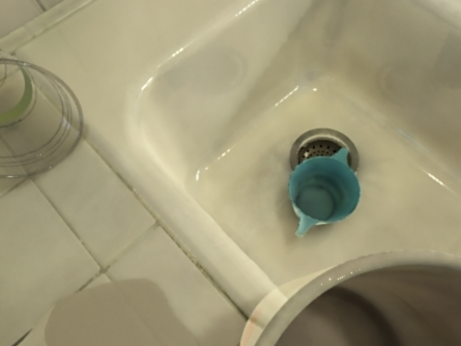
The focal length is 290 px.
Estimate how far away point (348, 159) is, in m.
0.49
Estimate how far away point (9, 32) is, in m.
0.29
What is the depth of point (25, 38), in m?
0.30
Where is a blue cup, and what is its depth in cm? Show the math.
Position in the image: (312, 193)
Opposite edges: (292, 202), (357, 178)
Size in the image = sqrt((357 - 292)^2 + (202 - 178)^2) = 69 px
True size ≈ 10.2 cm
Depth = focal length * true size / size in the image = 290 * 10.2 / 69 = 42.9 cm
